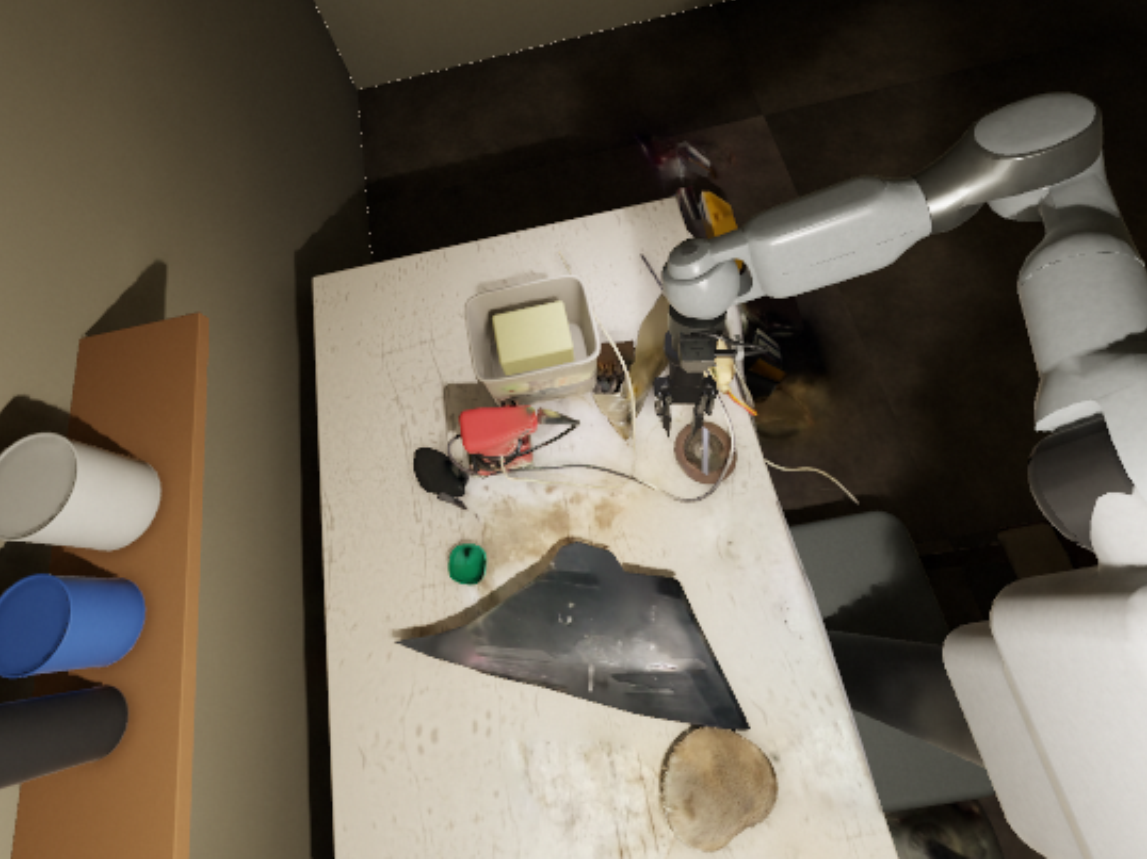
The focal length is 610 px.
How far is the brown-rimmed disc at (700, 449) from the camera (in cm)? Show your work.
True size ≈ 10.2 cm
Edge pixels: (691, 479), (710, 422)
Size in pixels = √((710 - 691)² + (479 - 422)²) = 60 px
Depth = focal length × true size / size in pixels = 610 × 10.2 / 60 = 103.7 cm
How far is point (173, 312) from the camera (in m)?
0.973
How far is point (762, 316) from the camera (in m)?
1.861
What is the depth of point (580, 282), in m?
0.979
